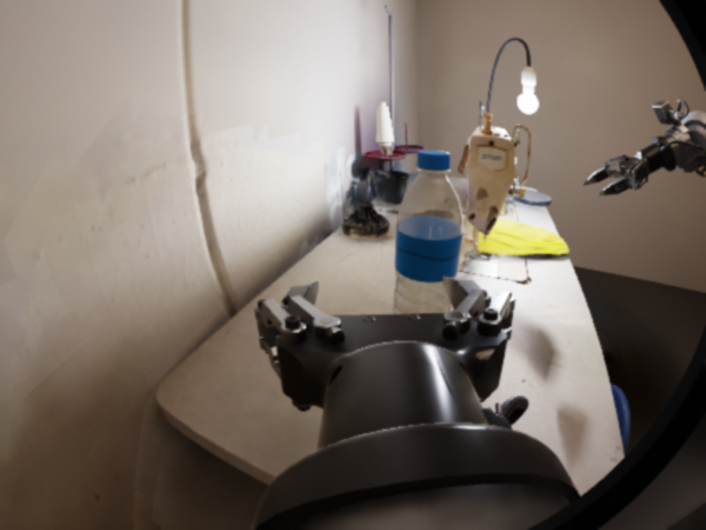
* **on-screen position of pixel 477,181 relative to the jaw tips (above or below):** Above
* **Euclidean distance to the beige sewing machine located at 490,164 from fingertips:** 0.370 m
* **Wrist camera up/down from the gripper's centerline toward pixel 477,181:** Up
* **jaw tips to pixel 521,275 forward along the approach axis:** 0.291 m
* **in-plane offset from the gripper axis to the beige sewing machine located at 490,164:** 0.194 m to the right, then 0.105 m up
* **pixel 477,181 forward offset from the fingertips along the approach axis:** 0.312 m
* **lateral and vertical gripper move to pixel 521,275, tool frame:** 0.267 m to the right, then 0.080 m down
